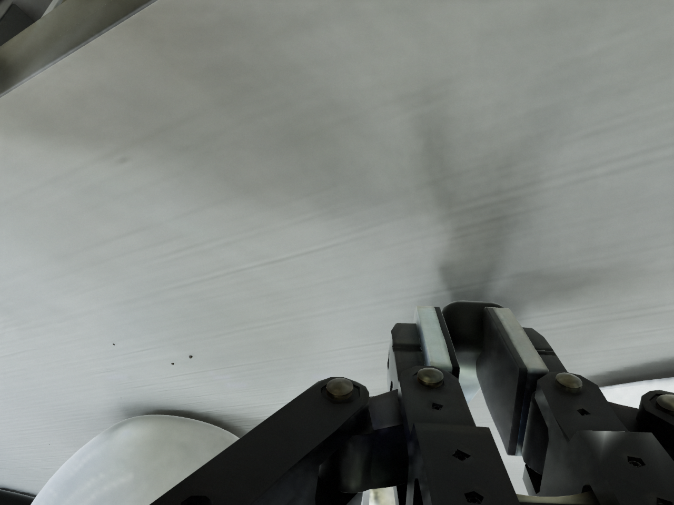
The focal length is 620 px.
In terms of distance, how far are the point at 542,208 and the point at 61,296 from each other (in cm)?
16.9

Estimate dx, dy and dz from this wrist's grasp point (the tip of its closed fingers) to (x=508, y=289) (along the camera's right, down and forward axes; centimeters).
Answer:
(1.7, -1.2, 1.1)

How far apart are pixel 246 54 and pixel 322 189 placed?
42 millimetres

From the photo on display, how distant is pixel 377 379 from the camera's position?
24.7 centimetres

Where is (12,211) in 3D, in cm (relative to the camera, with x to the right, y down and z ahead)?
(-9.5, -1.2, 18.2)

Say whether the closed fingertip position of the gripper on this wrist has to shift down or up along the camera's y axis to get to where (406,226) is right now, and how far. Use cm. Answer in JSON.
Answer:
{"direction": "up", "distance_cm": 3.0}

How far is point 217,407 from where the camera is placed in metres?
0.300

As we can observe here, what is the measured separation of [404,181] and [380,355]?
97 mm

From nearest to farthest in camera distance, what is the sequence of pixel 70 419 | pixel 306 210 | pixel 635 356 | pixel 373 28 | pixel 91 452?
pixel 373 28 < pixel 306 210 < pixel 635 356 < pixel 91 452 < pixel 70 419

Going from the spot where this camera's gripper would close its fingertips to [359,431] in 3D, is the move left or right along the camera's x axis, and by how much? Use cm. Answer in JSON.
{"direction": "left", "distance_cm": 2.9}

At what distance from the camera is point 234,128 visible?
141 mm

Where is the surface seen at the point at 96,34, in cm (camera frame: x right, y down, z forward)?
(-4.9, -4.4, 12.5)

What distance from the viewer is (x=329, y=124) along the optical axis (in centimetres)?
13.6

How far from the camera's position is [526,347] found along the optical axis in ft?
0.465

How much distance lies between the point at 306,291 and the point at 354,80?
0.087 metres

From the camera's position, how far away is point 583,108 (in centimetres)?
12.3

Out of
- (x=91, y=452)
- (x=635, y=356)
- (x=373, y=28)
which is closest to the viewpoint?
(x=373, y=28)

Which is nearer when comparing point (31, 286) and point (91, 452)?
point (31, 286)

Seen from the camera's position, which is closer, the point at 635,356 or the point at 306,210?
the point at 306,210

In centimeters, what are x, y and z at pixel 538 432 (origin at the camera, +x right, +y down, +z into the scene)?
(4.1, 3.6, 12.5)

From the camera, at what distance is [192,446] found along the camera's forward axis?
288mm

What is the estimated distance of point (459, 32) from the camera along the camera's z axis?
113 mm

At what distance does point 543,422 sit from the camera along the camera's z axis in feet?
0.406

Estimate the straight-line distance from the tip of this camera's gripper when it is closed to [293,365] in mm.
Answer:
95

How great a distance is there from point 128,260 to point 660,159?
0.497ft

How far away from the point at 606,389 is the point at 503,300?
5.7cm
